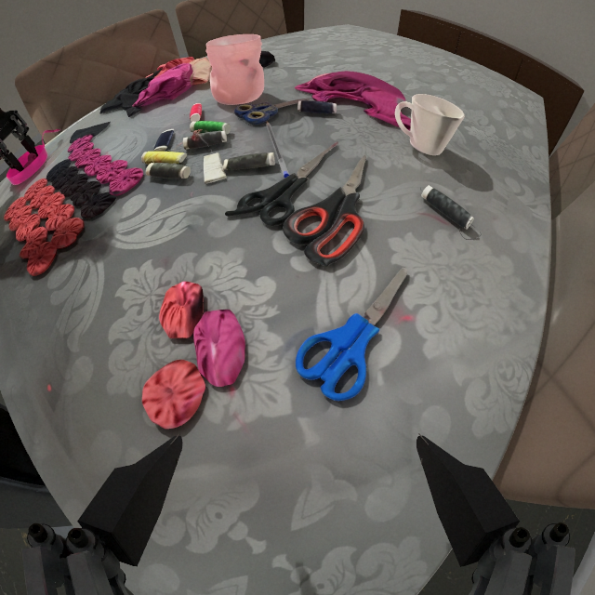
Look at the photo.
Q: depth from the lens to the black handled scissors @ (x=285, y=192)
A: The camera is 29.3 cm from the black handled scissors @ (x=285, y=192).
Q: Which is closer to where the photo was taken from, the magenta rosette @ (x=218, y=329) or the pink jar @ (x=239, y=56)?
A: Should be the magenta rosette.
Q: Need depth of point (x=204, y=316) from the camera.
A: About 22.2 cm.
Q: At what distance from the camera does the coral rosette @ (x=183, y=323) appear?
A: About 22.0 cm from the camera.
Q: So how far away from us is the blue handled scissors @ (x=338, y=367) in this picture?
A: It's about 20.5 cm away.
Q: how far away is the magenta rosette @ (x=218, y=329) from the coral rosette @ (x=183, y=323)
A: Approximately 2.9 cm.
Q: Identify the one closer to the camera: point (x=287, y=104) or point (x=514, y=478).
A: Point (x=514, y=478) is the nearer one.
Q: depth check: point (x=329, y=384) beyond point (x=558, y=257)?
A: nope
